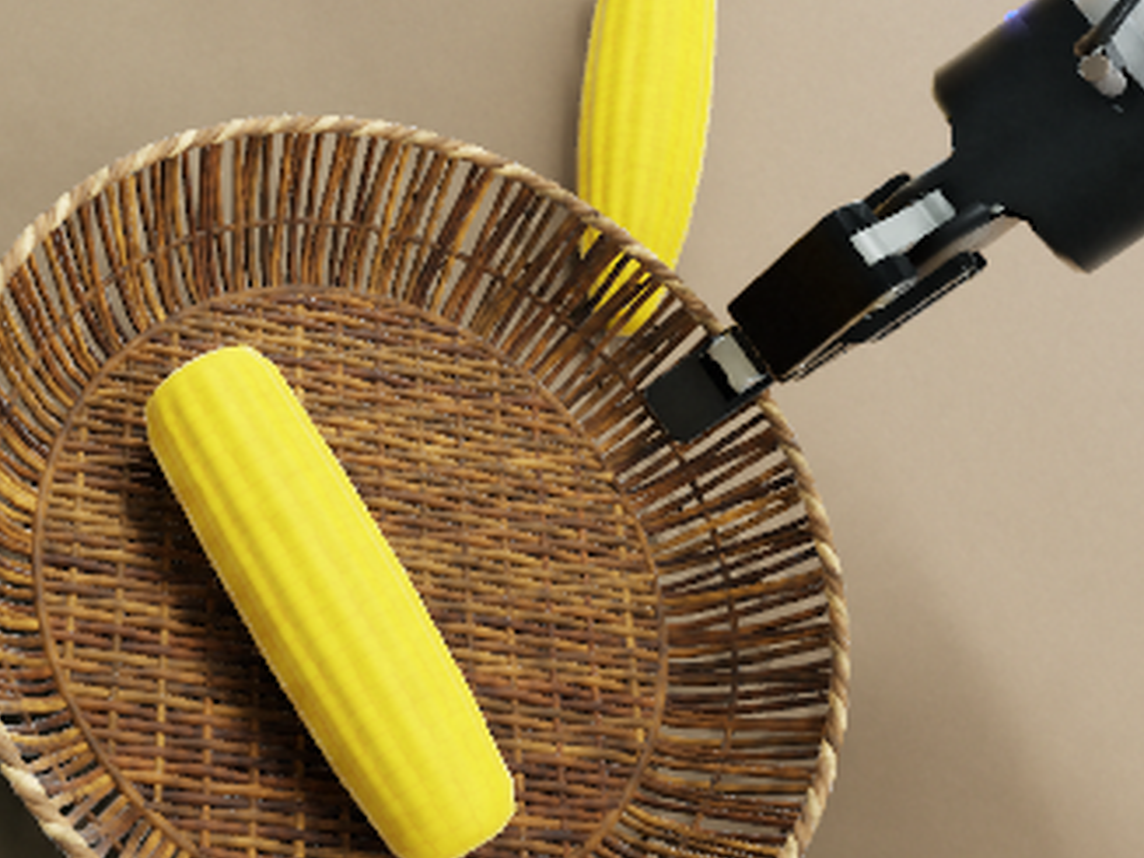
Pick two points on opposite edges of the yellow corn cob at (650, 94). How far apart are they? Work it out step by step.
Real size ≈ 4.8 cm
Opposite edges: (581, 87), (709, 100)
Size in pixels = √((709 − 581)² + (100 − 87)²) = 129 px
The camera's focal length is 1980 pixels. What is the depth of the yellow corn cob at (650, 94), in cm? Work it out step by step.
Depth = focal length × real size / size in pixels = 1980 × 4.8 / 129 = 73.7 cm
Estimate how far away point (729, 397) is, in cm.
62.3
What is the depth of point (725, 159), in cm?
80.1
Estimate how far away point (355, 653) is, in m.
0.526
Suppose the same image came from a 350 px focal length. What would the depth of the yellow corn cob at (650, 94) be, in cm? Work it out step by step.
Depth = focal length × real size / size in pixels = 350 × 4.8 / 129 = 13.0 cm
